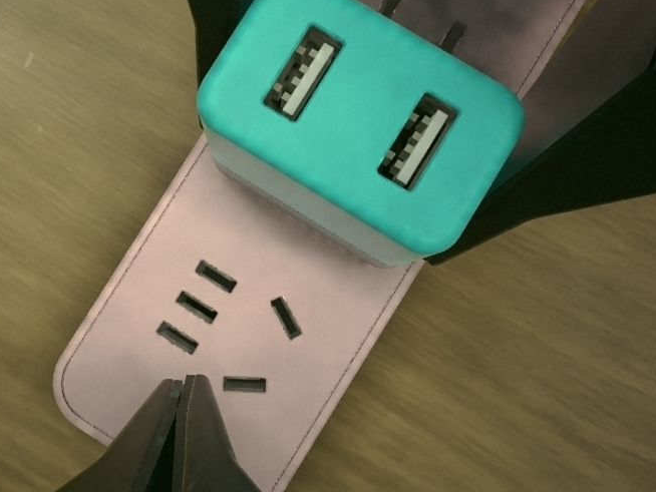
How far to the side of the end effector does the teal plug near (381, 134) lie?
right 1.0 inches

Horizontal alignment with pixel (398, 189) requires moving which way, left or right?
right

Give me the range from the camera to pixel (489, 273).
roughly 7.6 inches

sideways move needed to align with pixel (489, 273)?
right 2.3 inches

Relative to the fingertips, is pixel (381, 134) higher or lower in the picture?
higher

